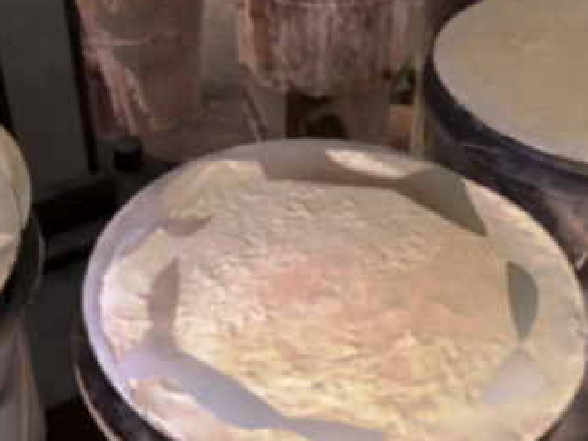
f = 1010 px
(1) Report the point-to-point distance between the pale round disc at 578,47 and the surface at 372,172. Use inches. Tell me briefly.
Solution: Best guess: 13.0 in.
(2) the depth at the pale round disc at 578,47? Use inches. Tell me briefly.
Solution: About 44.4 in from the camera.
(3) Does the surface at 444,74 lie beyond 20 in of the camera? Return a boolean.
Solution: True
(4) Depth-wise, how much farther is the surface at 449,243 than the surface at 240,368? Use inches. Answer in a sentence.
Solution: The surface at 449,243 is farther by 4.6 in.
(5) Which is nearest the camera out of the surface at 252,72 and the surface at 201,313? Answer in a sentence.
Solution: That's the surface at 201,313.
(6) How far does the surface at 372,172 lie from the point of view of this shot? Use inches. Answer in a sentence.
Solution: I'd estimate 37.7 in.
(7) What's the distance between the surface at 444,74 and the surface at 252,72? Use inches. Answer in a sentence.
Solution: I get 37.9 in.
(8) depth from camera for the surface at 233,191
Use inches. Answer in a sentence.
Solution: It's about 36.2 in away.
